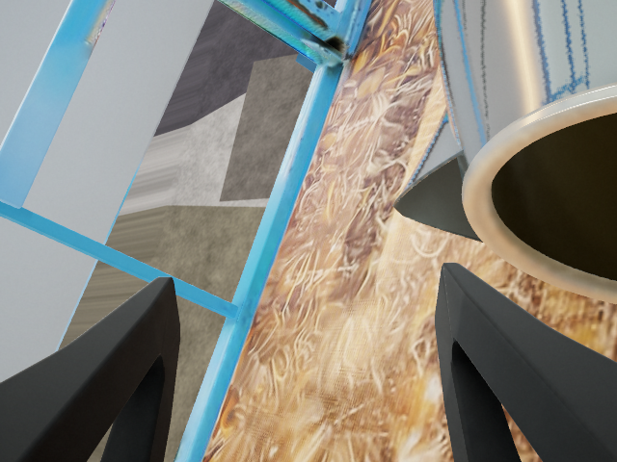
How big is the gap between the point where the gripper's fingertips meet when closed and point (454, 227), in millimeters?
87

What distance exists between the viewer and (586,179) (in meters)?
0.21

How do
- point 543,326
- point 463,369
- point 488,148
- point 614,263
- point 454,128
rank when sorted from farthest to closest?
point 614,263 > point 454,128 > point 488,148 > point 463,369 > point 543,326

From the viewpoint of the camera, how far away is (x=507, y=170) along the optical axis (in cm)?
18.8

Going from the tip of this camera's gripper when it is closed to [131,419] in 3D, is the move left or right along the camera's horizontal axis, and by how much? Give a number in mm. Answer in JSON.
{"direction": "left", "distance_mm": 29}

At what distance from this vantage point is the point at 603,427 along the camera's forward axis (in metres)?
0.06

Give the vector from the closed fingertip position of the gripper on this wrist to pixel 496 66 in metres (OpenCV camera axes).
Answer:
(0.039, -0.046, 0.013)

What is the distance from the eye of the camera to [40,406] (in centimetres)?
7.2

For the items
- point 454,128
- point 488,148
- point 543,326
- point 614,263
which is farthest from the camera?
point 614,263

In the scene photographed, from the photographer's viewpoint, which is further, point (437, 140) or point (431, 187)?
point (431, 187)

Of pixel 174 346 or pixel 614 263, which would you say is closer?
pixel 174 346

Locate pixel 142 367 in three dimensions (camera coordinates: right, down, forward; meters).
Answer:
(-0.025, 0.020, 0.100)

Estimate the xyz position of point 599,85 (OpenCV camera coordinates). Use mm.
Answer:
(50, -25, 116)

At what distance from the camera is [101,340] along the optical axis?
0.298ft

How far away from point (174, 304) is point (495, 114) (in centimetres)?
7.5

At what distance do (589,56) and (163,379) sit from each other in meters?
0.09

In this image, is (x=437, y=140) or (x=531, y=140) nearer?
(x=531, y=140)

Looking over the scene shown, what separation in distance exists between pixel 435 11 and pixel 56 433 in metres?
0.15

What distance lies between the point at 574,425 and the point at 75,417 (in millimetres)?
53

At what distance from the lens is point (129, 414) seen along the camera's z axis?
0.11 m

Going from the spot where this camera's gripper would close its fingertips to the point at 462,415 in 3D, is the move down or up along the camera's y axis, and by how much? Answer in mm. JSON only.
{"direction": "down", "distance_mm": 17}

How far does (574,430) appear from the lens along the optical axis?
0.215 ft

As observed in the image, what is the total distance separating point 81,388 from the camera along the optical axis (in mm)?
77

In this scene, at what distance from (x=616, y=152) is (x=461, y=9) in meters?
0.09

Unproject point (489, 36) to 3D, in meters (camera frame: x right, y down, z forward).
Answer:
(0.038, -0.041, 0.140)

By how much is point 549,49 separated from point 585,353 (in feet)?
0.22

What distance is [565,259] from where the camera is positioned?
187mm
